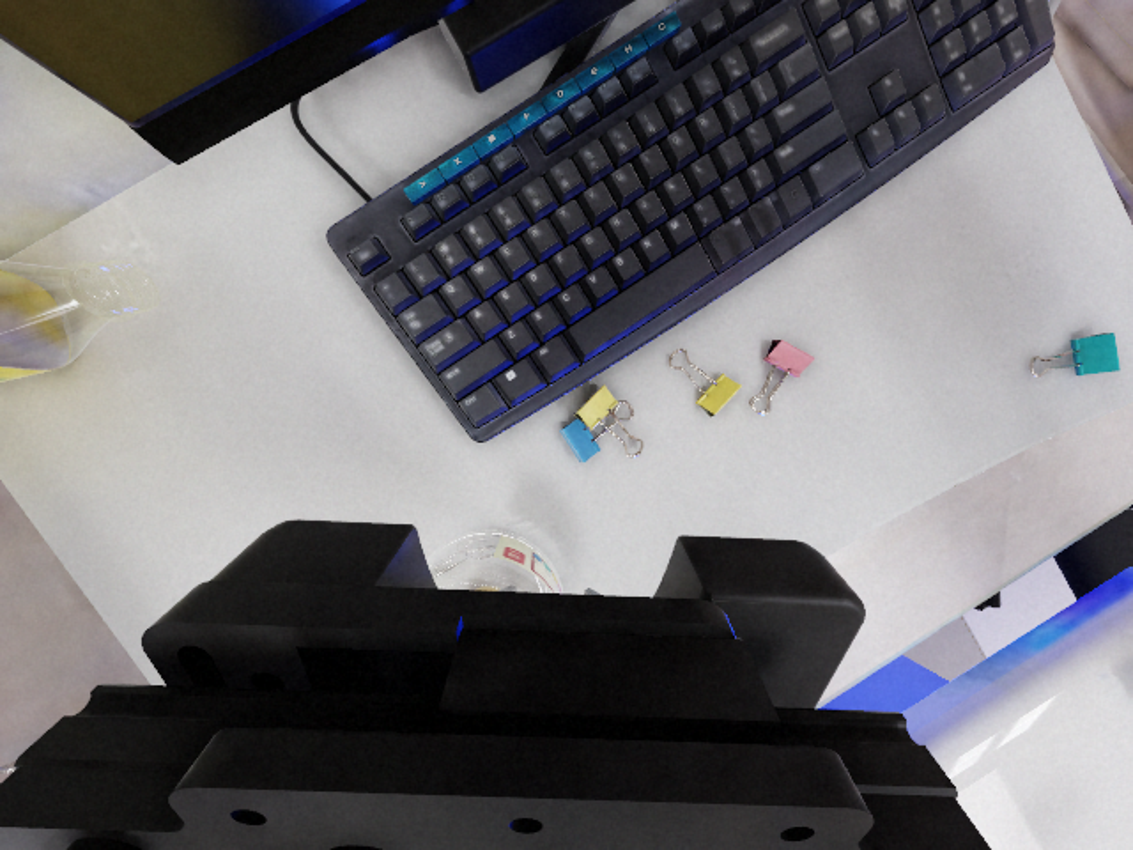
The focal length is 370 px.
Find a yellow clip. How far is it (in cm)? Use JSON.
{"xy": [592, 409], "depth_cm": 23.0}
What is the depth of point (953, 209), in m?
0.25
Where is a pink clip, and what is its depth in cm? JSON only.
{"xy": [781, 351], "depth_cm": 23.9}
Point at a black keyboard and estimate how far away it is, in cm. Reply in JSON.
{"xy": [648, 179], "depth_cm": 20.9}
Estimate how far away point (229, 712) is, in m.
0.04
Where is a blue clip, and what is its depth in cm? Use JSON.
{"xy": [581, 450], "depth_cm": 23.3}
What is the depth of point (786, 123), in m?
0.21
